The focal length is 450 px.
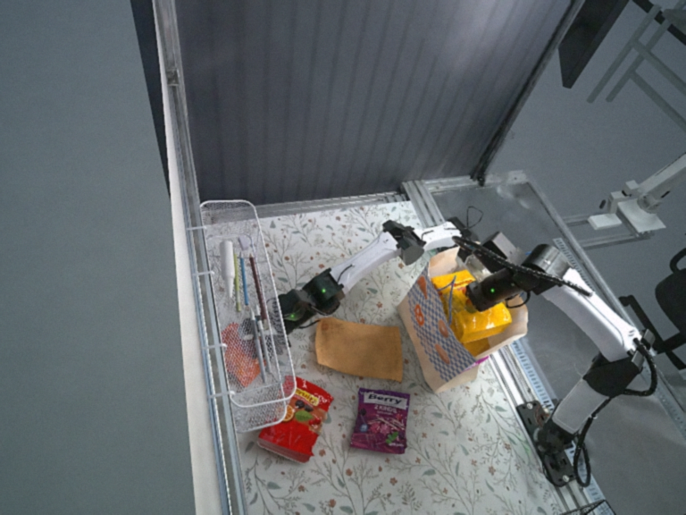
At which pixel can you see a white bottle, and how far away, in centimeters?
[225, 257], 87.9 centimeters

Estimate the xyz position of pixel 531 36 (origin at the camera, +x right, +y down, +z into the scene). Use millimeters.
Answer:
(519, -607, 1241)

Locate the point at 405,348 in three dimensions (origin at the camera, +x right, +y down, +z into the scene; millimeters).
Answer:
(175, 251, 1253)

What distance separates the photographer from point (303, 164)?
54.92 inches

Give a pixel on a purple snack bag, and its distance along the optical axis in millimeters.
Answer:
(374, 413), 1107 millimeters

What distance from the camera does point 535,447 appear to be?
3.775 feet

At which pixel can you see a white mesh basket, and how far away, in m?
(279, 401), 0.656 m

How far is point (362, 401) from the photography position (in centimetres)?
113.1

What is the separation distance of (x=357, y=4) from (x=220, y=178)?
61.9 cm

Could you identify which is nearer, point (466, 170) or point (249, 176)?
point (249, 176)

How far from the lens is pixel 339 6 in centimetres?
101.9

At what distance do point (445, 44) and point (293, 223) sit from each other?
2.189 ft

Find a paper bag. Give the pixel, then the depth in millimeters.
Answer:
(431, 331), 1085 millimeters

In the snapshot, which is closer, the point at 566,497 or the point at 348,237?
the point at 566,497

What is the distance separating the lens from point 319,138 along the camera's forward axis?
132.6 centimetres

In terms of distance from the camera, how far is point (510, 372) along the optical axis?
4.169 ft

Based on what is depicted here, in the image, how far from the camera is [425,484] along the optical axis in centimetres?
105.9

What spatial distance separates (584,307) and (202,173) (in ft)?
3.411

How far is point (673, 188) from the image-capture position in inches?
60.88

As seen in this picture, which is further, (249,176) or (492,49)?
(249,176)

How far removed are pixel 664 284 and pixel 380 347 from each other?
1481mm
